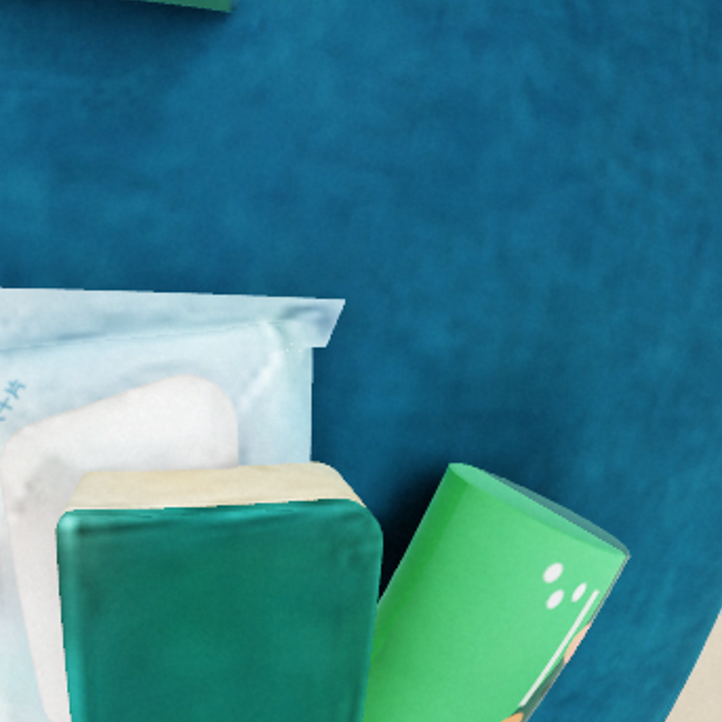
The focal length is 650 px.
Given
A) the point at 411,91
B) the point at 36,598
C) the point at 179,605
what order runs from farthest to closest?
the point at 411,91 → the point at 36,598 → the point at 179,605

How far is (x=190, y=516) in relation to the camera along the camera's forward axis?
5.21 inches

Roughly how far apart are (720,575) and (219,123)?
0.302 meters

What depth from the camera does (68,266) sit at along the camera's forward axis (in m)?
0.200

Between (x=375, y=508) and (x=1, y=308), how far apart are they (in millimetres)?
146

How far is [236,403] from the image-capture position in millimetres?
170

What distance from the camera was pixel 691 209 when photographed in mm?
248

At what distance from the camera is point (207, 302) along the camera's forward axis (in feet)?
0.568

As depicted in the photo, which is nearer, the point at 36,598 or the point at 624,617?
the point at 36,598

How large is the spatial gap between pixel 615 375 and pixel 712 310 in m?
0.059

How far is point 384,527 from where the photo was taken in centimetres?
23.5

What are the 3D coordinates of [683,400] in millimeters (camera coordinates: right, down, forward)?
(140, 18, 257)

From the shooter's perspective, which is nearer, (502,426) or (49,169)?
(49,169)

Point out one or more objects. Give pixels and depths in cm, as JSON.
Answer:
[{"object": "light blue wipes pack", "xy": [184, 382], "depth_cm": 16.2}]

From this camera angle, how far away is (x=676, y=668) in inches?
10.98

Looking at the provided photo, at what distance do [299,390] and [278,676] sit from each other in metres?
0.075

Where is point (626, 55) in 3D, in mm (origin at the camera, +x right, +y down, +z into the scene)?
(116, -122, 235)

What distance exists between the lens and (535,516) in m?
0.177
